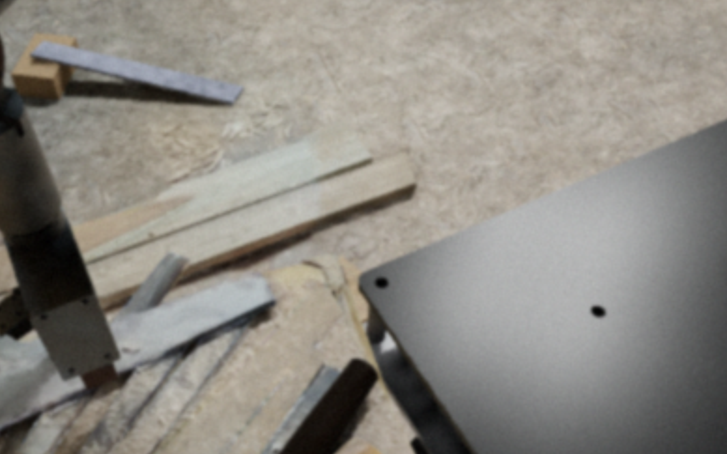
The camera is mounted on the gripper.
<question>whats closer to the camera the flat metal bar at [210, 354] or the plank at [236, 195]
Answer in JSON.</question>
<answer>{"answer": "flat metal bar"}</answer>
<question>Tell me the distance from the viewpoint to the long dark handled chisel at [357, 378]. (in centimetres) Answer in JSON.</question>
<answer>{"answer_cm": 66.3}</answer>
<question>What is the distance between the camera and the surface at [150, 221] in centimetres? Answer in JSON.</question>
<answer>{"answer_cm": 129.0}</answer>
